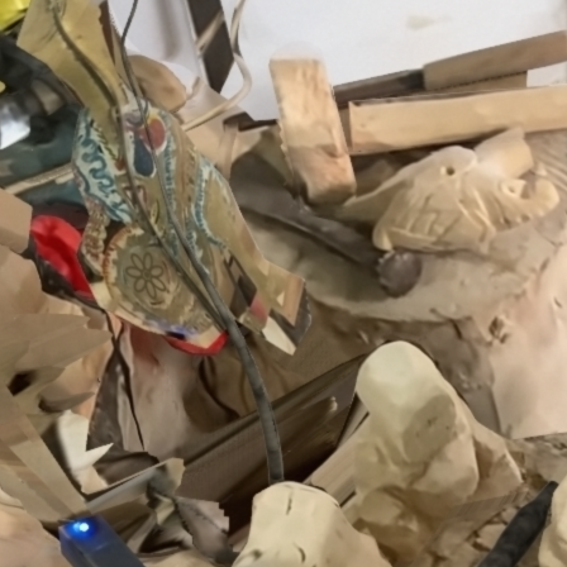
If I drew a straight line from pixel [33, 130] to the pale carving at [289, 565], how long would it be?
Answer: 0.64 m
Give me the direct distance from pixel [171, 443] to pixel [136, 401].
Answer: 0.06 m
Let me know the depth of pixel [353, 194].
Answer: 2.43 m
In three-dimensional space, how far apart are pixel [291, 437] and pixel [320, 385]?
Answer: 0.04 m
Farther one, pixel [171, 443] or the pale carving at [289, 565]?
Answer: pixel [171, 443]
